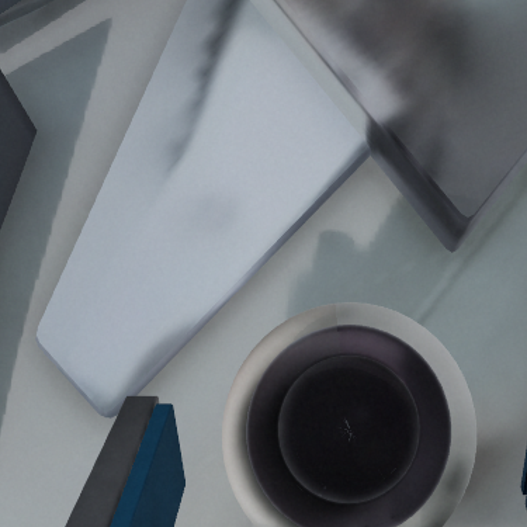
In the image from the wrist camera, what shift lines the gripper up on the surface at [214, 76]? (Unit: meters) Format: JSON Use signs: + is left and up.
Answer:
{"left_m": 0.051, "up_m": 0.030}
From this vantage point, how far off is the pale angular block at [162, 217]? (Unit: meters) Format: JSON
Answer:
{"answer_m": 0.231}
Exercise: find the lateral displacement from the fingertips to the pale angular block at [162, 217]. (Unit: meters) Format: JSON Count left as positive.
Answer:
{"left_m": 0.065}
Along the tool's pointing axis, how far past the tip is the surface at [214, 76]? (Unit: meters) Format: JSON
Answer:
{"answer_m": 0.147}
